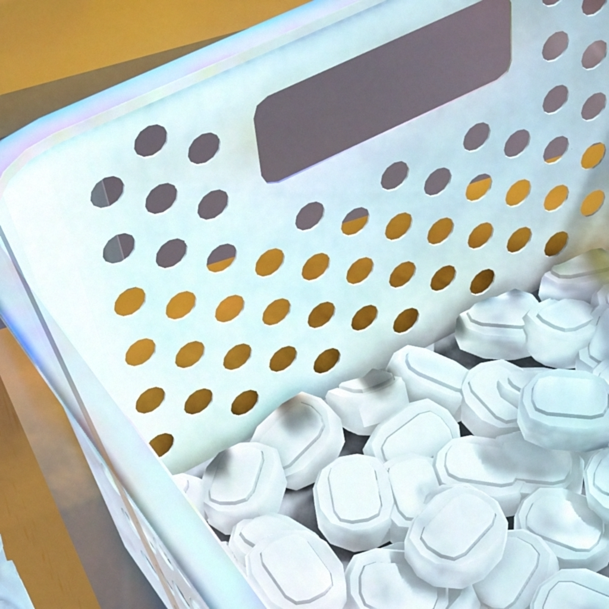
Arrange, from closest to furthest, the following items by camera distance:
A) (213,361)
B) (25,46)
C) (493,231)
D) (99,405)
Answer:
(99,405) → (213,361) → (493,231) → (25,46)

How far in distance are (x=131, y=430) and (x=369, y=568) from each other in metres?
0.098

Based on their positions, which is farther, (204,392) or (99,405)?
(204,392)

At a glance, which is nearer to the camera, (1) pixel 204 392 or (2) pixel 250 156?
(2) pixel 250 156

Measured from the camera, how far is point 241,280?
1.327 ft

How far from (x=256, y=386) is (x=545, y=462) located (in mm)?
69

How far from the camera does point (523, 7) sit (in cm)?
40.5

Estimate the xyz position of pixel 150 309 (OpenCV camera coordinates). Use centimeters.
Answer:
(-3.3, 0.1, 39.4)

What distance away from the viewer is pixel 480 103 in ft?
1.360

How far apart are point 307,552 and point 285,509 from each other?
4.5 cm

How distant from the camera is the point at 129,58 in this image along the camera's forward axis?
0.540 meters

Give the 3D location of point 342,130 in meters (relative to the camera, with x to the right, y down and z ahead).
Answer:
(0.026, -0.120, 1.257)

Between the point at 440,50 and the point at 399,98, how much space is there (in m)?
0.059

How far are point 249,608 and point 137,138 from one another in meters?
1.001

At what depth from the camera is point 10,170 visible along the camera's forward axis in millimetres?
347

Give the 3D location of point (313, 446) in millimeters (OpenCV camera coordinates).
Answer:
(2, 33, 422)

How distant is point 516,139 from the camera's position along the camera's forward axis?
1245 millimetres

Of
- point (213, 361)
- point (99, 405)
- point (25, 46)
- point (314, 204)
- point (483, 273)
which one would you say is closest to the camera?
point (99, 405)

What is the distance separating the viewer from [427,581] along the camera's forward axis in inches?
15.11

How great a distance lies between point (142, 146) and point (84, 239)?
0.889 m

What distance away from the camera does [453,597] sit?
38.9cm

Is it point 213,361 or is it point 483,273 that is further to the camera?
point 483,273

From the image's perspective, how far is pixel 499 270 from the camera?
0.453 meters
